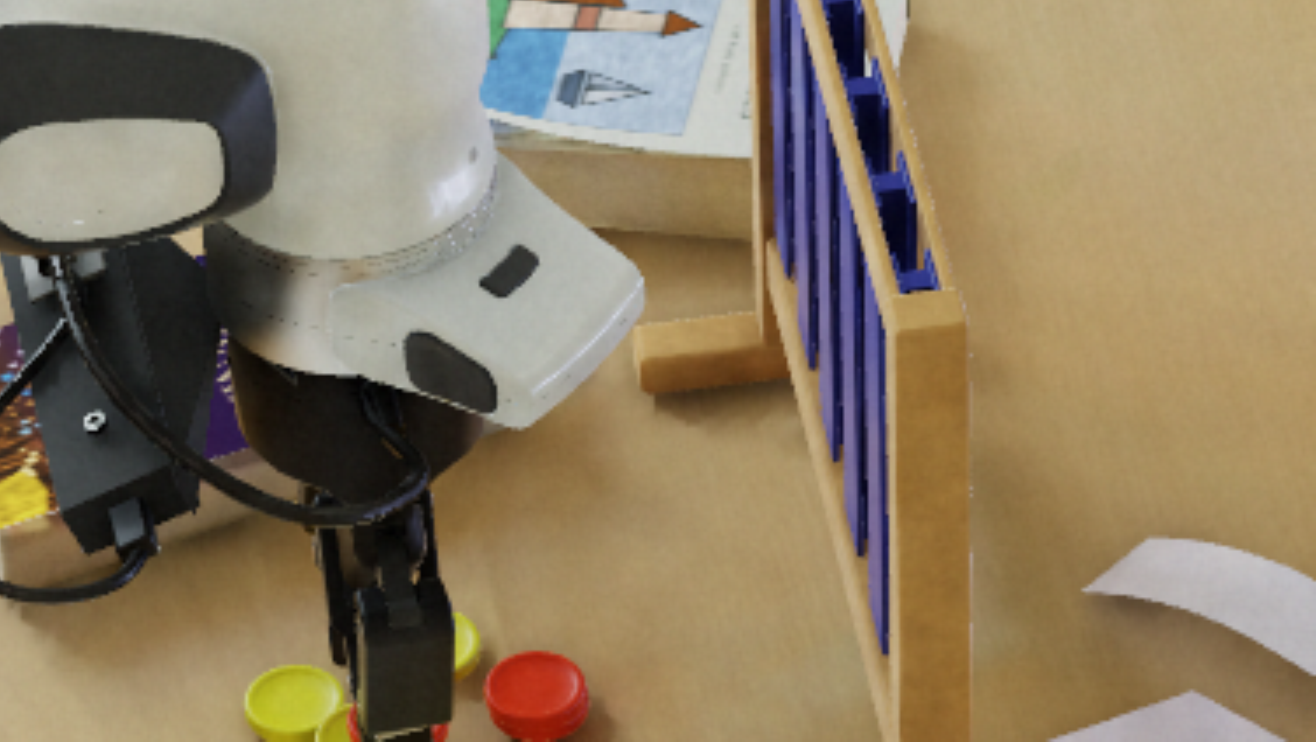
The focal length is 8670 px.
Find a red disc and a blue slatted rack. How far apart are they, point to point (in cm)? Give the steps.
Red disc: at (519, 705), depth ≈ 271.4 cm
Blue slatted rack: at (813, 103), depth ≈ 269.3 cm
Gap across the image ≈ 21.0 cm
Depth gap = 271.4 - 269.3 = 2.1 cm
Total distance = √(gap across the image² + depth gap²) = √(21.0² + 2.1²) = 21.1 cm
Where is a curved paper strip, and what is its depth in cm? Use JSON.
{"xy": [1149, 568], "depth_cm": 274.7}
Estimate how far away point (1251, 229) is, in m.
2.886
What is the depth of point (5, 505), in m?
2.772
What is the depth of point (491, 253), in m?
2.544
